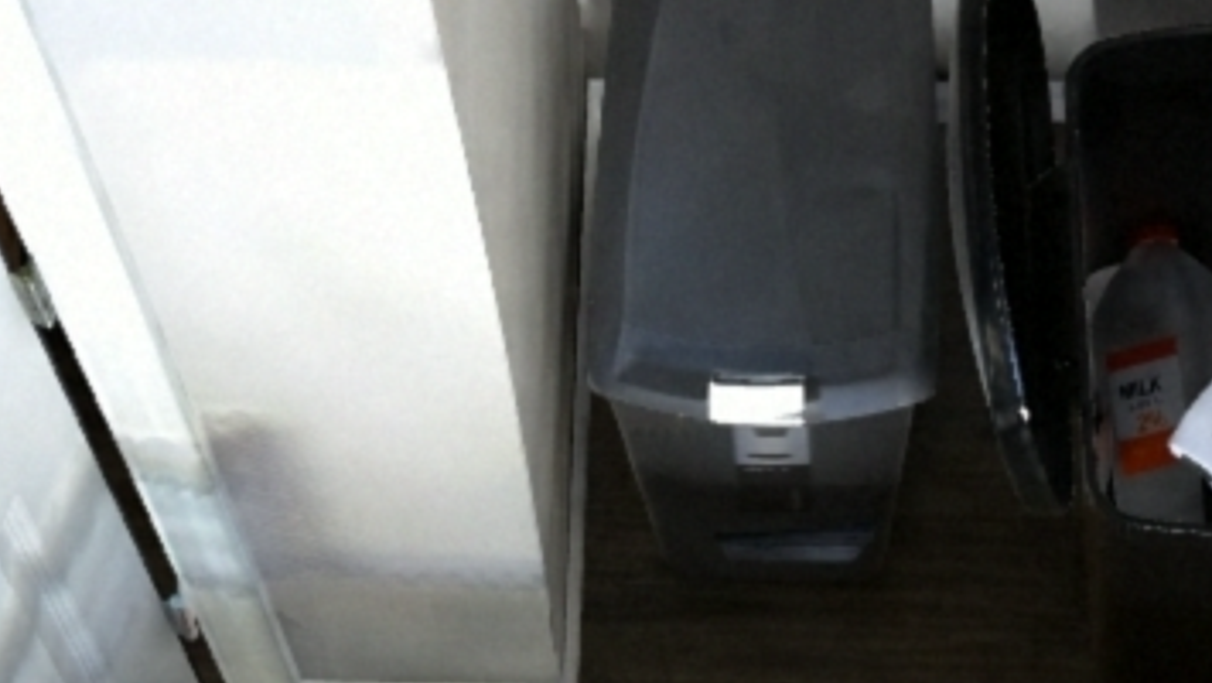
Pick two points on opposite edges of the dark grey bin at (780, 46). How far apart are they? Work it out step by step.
True span ~ 25.2 cm
Edge pixels: (594, 186), (938, 186)
Span in the image = 938 - 594 = 344 px
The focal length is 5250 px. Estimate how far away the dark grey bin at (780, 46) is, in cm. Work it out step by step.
Distance = focal length * true span / span in the image = 5250 * 25.2 / 344 = 384.6 cm
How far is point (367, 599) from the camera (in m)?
4.13
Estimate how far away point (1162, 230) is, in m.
4.21
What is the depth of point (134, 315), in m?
3.48
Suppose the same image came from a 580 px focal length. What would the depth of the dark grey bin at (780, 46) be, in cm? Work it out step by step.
Distance = focal length * true span / span in the image = 580 * 25.2 / 344 = 42.5 cm
